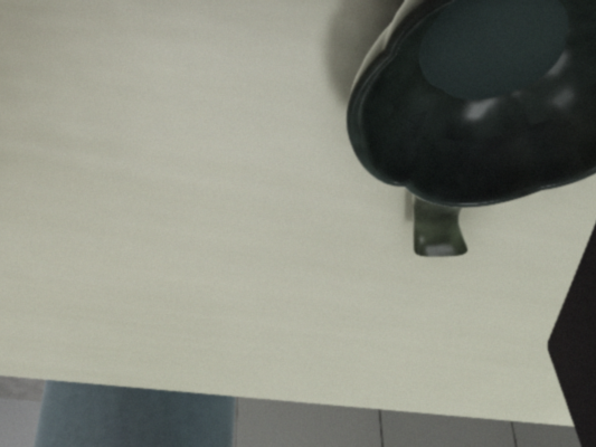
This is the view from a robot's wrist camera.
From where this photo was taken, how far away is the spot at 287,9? 0.160 metres or so.
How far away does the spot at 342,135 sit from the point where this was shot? The depth is 0.194 metres.
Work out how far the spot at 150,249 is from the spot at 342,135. I'd say 0.081 metres.
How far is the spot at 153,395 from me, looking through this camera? I'd estimate 0.553 metres.
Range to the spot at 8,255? I'd estimate 0.239 metres.
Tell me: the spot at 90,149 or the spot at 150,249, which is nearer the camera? I'd say the spot at 90,149.
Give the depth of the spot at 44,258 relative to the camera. Somewhere near 0.241 metres.
